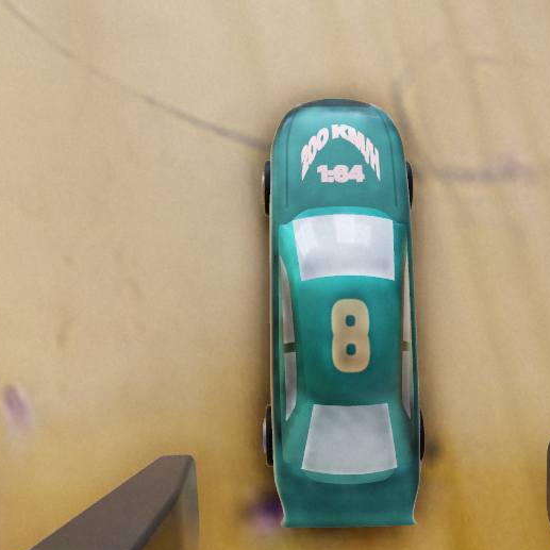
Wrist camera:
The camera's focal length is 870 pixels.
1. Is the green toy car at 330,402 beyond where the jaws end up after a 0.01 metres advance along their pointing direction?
Yes
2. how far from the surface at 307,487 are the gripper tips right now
1.1 inches
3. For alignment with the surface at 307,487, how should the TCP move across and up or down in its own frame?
Left 0.3 inches, down 0.5 inches
